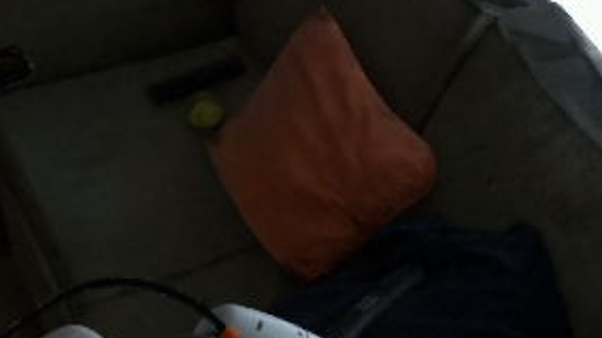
The photo places the remote control at pixel (349, 332) at a depth of 2.19 m.
Weighing the black remote at pixel (222, 71) against the point at (481, 237) for camera distance, the nearer is the point at (481, 237).
The vector from the black remote at pixel (222, 71) to the remote control at pixel (349, 332) has a length of 0.81 m.
Between the point at (105, 164) and the point at (454, 249), the one that comes first in depth is the point at (454, 249).
